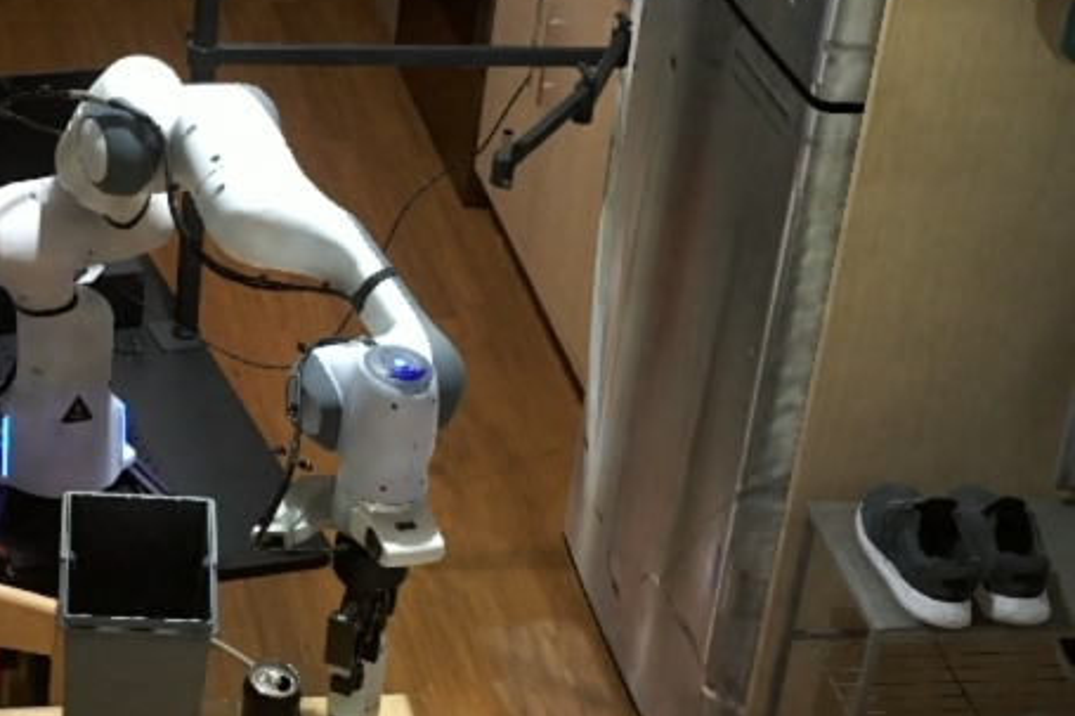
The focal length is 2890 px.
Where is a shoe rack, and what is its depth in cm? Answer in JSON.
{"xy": [832, 525], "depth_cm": 390.3}
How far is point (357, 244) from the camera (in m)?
2.894
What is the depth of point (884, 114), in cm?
372.6
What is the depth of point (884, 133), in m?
3.740
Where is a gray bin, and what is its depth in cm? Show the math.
Location: (140, 691)
Opposite edges: (61, 698), (202, 702)
Apparent size = √((202 - 61)² + (702 - 698)²) = 141 px
True size ≈ 13.2 cm
Distance from the camera = focal length × true size / apparent size = 2890 × 13.2 / 141 = 270.6 cm
